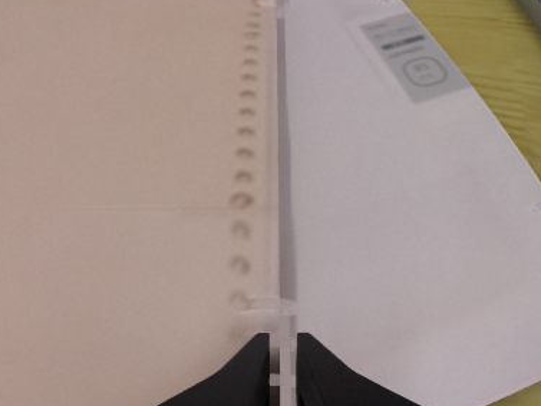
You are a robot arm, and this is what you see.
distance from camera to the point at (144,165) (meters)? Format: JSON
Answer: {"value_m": 0.150}
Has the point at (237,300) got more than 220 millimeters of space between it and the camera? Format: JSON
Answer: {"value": false}
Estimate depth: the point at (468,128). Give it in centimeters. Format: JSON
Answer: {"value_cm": 20.1}
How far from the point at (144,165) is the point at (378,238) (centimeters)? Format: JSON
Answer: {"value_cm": 8.7}
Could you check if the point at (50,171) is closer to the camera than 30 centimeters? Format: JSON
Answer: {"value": true}
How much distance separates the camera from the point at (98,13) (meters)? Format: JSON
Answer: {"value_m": 0.214}
